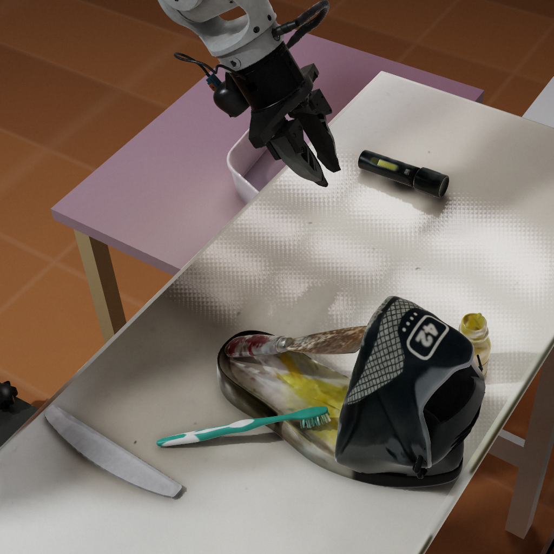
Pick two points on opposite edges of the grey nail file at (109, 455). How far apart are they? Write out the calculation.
True size ≈ 3.0 cm
Edges: (101, 468), (117, 444)
Size in pixels = √((117 - 101)² + (468 - 444)²) = 29 px
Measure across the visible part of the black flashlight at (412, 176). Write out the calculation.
True size ≈ 12.2 cm
Edges: (358, 158), (447, 188)
Size in pixels = √((447 - 358)² + (188 - 158)²) = 94 px
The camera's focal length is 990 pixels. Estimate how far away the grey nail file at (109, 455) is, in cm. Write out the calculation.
Depth = focal length · true size / size in pixels = 990 · 3.0 / 29 = 102.4 cm
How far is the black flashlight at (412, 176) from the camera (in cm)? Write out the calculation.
Depth = focal length · true size / size in pixels = 990 · 12.2 / 94 = 128.5 cm
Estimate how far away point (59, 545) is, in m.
0.956
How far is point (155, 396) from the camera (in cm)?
107.5
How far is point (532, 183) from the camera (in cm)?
128.2
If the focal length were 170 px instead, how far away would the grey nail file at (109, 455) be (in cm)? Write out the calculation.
Depth = focal length · true size / size in pixels = 170 · 3.0 / 29 = 17.6 cm
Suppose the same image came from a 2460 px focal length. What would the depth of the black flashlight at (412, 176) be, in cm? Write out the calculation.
Depth = focal length · true size / size in pixels = 2460 · 12.2 / 94 = 319.3 cm
